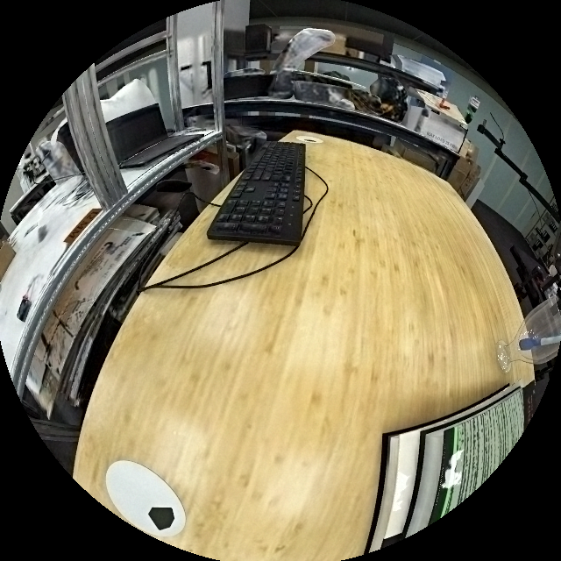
**How much extra depth does the laptop @ (124, 140) have over the black keyboard @ (279, 184)?
(A) 13.6cm
(B) 27.2cm
(C) 54.4cm
(D) 6.8cm**
(A) 13.6cm

**How much extra depth does the white box @ (433, 128) have over pixel (316, 191)?
(A) 61.8cm
(B) 28.2cm**
(B) 28.2cm

**How much extra depth does pixel (295, 193) have over pixel (450, 335)?
(A) 47.4cm
(B) 10.3cm
(C) 101.8cm
(D) 22.0cm**
(B) 10.3cm

**Pixel (387, 472): less than 4.2cm from camera?
(A) No
(B) Yes**
(A) No

